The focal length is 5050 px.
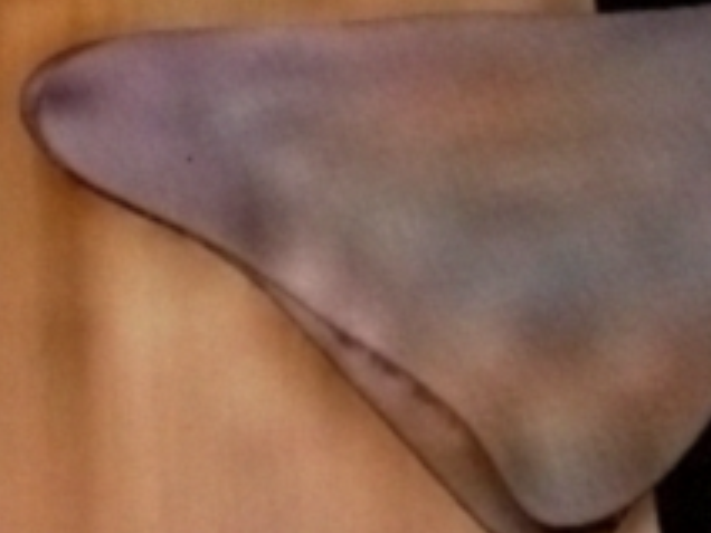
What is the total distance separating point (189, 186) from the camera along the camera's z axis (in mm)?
930

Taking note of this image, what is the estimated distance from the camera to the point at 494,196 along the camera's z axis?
3.033ft

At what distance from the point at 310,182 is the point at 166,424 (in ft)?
0.182

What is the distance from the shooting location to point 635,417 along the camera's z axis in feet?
2.925

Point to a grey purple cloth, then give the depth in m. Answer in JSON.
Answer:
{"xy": [367, 182], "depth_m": 0.927}

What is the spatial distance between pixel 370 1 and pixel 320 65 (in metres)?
0.026

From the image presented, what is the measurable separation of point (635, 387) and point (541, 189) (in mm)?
48

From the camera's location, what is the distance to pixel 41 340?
36.13 inches

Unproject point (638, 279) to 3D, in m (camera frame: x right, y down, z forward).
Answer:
(0.051, 0.002, 0.911)

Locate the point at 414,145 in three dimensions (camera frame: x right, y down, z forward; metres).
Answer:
(0.011, -0.022, 0.933)

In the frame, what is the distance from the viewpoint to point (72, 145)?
93.5 cm

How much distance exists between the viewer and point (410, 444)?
2.945 feet

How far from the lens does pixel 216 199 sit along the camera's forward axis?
3.044 ft

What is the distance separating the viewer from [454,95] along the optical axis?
0.941 metres

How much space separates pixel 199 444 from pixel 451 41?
0.099m
